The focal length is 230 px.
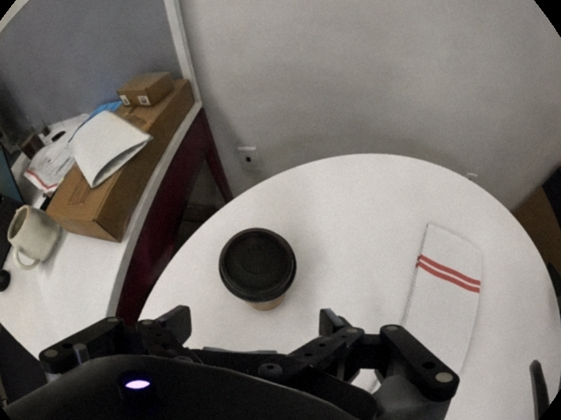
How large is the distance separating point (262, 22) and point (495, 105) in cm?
75.4

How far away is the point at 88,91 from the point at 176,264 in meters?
0.707

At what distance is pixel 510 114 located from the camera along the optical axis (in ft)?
1.539

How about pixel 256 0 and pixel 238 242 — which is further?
pixel 256 0

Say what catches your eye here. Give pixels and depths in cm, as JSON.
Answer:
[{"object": "black laptop", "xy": [13, 194], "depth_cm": 36.2}, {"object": "small brown cardboard box", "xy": [148, 87], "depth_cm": 40.3}, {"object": "large brown cardboard box", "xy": [80, 217], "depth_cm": 28.2}, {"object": "white mug", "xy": [39, 235], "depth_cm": 28.2}]

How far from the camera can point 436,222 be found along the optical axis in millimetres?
359

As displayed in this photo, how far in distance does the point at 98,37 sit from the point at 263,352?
30.84 inches

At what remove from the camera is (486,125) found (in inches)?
21.41

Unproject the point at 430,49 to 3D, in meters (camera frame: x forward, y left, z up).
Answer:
(0.409, -0.390, 0.417)

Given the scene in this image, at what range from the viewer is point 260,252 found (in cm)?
23.3

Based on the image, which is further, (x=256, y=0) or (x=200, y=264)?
(x=256, y=0)

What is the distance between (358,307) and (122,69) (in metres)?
0.804

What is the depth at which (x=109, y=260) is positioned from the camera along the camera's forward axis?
0.326 meters

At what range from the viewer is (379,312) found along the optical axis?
0.929 ft

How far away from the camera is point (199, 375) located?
2.3 centimetres

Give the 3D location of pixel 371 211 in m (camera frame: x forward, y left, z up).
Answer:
(0.374, -0.156, -0.002)

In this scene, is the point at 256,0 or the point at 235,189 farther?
the point at 235,189

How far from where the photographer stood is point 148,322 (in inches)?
3.62
